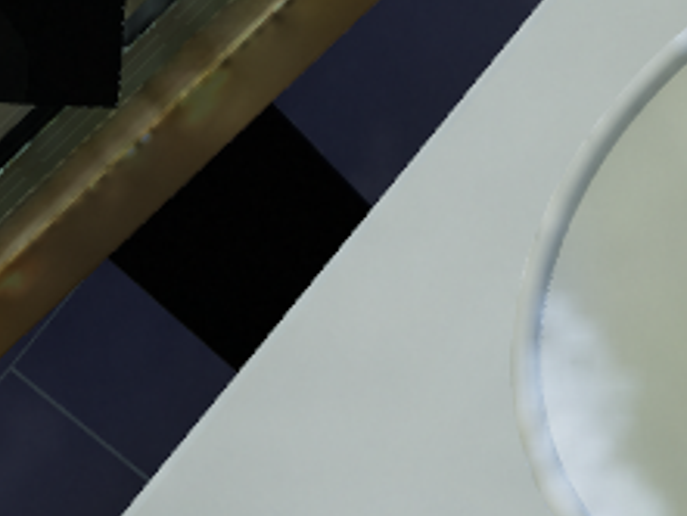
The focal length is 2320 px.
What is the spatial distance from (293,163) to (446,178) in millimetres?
493

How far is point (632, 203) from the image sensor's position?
26.0cm

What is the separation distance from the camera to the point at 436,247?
1.410ft

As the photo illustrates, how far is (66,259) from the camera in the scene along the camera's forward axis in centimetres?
72.9

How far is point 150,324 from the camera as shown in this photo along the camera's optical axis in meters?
1.800

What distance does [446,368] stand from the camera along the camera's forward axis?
412 mm

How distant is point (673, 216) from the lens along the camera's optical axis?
0.264 meters

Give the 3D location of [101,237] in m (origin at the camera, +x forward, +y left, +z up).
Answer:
(0.731, 0.076, 0.006)

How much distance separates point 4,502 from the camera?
1.778 m

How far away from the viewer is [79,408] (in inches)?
70.50

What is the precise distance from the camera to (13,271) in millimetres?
722

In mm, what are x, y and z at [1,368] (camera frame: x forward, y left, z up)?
(1867, 275, -89)

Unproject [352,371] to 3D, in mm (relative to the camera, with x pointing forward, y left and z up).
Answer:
(424, -2, -21)
